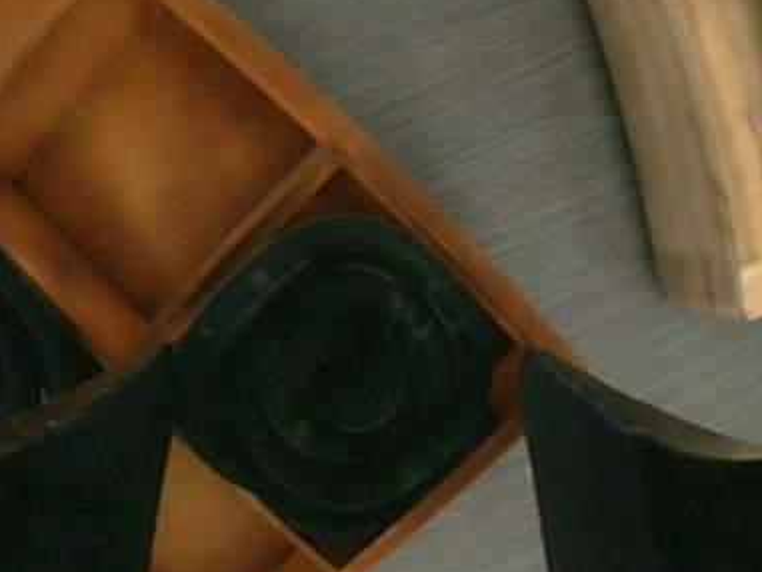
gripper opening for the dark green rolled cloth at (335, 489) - 0.078m
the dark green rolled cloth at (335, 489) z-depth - 0.158m
